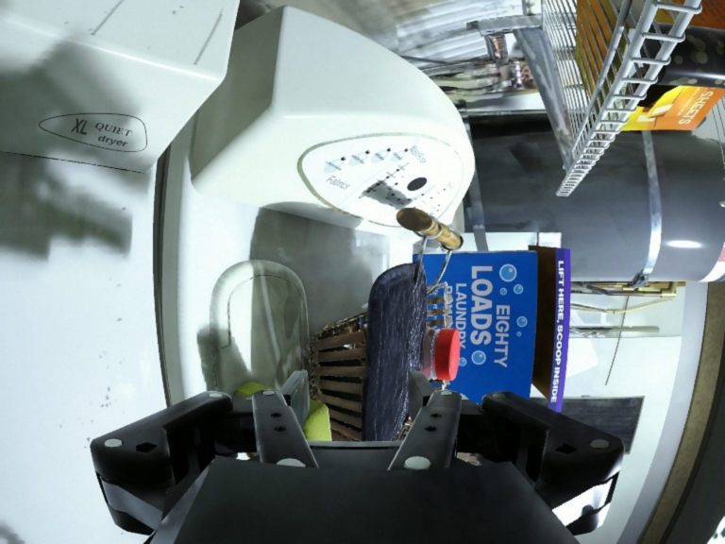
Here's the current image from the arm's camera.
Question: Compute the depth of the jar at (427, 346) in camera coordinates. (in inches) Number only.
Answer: 15.1

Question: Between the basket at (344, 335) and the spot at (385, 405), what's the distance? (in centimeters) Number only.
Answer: 7.0

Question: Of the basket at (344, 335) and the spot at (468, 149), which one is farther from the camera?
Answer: spot at (468, 149)

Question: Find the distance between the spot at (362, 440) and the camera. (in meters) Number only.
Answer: 0.238

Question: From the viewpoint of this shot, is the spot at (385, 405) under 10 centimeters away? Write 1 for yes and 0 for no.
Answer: 0

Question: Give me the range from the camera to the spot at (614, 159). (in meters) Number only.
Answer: 0.701

